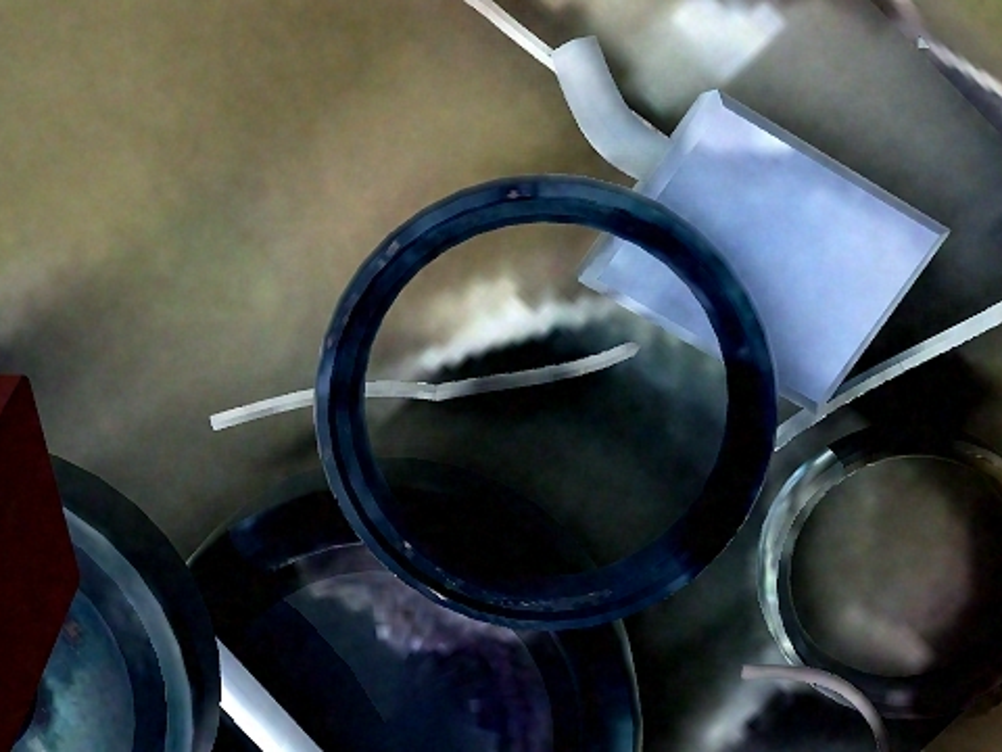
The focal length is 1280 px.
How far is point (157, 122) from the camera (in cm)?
19.8
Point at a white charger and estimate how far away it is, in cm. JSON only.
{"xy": [817, 285], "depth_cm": 17.8}
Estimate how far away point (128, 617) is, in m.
0.163
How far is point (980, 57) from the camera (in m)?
0.175
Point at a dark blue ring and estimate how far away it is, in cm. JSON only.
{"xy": [491, 585], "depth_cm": 18.1}
